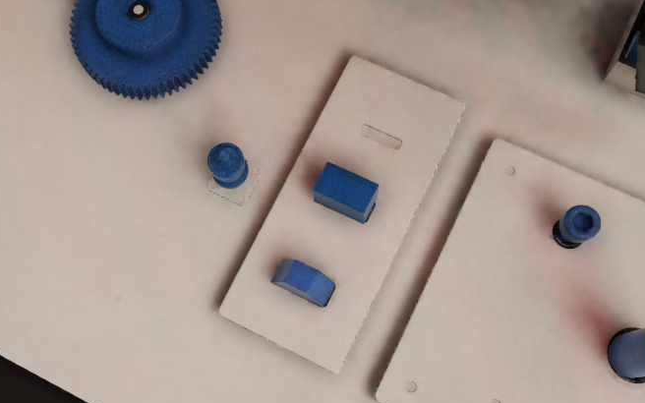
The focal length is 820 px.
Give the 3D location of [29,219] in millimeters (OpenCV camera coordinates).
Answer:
(-117, 7, 325)

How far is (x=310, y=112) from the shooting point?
0.33 m

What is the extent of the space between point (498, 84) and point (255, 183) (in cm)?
10.7

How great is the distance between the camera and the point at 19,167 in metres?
0.33

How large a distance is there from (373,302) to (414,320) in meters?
0.02

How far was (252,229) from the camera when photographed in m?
0.32

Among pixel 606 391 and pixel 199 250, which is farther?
pixel 199 250

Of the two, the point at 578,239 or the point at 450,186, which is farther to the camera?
the point at 450,186

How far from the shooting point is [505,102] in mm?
332

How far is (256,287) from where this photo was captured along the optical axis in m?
0.31

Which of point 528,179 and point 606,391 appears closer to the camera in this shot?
point 606,391

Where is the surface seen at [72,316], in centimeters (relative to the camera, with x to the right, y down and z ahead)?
(-9.6, 4.4, 31.5)

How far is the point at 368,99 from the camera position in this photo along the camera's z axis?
0.33m

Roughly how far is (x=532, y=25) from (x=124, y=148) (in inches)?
6.91

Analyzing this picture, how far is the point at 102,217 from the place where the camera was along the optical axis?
324 mm

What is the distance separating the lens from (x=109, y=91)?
1.105 feet

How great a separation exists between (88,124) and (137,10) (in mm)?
51
